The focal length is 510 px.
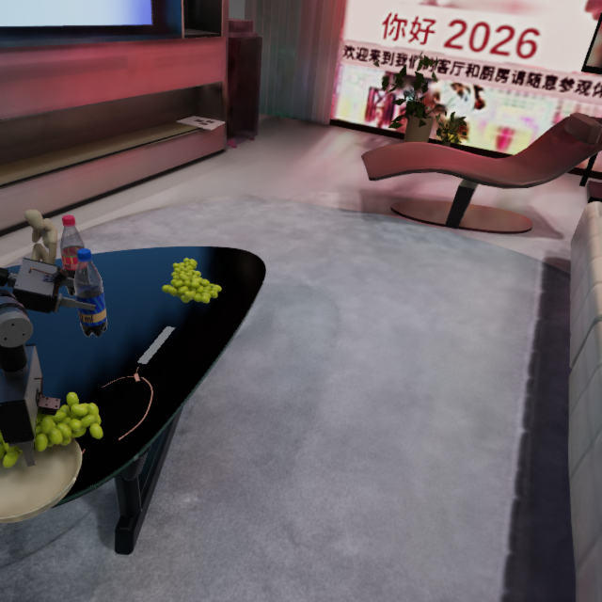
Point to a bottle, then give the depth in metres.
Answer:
[84, 291], 1.203 metres

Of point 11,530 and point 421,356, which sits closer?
point 11,530

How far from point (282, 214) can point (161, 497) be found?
2050mm

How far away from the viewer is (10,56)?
2.297 m

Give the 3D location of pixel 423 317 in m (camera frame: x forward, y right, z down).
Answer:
(2.243, 0.540, 0.072)

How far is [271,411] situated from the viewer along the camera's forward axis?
65.27 inches

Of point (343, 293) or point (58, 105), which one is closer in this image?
point (343, 293)

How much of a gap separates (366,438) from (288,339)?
1.839 ft

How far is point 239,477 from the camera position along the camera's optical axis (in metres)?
1.426

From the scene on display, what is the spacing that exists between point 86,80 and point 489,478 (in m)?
2.680

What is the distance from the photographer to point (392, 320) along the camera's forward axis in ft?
7.214

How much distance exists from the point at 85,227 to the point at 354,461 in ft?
6.453

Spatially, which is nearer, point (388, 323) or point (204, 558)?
point (204, 558)

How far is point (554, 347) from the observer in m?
2.137

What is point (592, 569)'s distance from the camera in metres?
1.111

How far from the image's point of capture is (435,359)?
6.509 feet

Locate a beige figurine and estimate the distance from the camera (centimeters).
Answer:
(49, 230), 140.1 centimeters

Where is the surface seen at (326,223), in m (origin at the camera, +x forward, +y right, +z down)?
(3.048, 0.155, -0.464)

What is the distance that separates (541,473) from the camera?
5.060 ft
